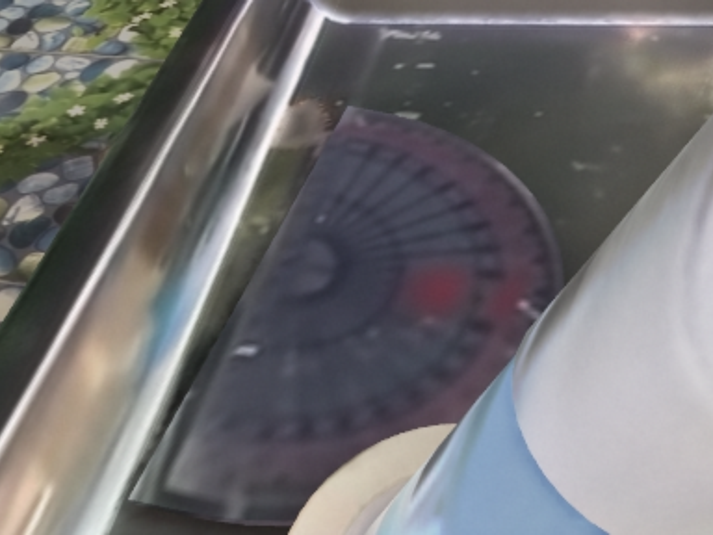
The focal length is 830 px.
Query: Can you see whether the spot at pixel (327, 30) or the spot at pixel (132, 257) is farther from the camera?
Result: The spot at pixel (327, 30)
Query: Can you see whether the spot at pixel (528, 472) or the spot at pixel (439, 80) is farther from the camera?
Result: The spot at pixel (439, 80)
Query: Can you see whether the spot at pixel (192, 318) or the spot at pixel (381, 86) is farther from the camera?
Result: The spot at pixel (381, 86)
